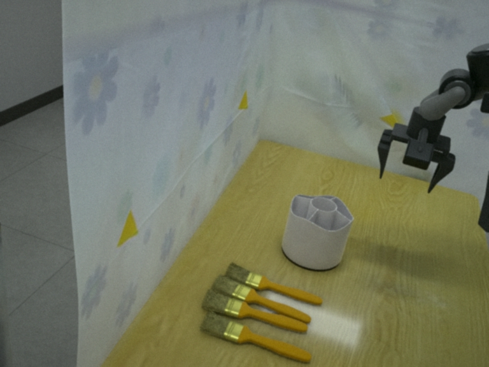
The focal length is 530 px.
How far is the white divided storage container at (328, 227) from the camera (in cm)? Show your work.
Physical span ~ 15.9 cm
Edges: (308, 270), (325, 195)
Span in pixels = sqrt((325 - 308)**2 + (270 - 195)**2) = 77 px
Depth = focal length * physical span / span in pixels = 530 * 15.9 / 77 = 109.4 cm
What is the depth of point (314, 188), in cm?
130.3
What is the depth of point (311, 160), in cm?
143.6
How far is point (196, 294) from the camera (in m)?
0.910
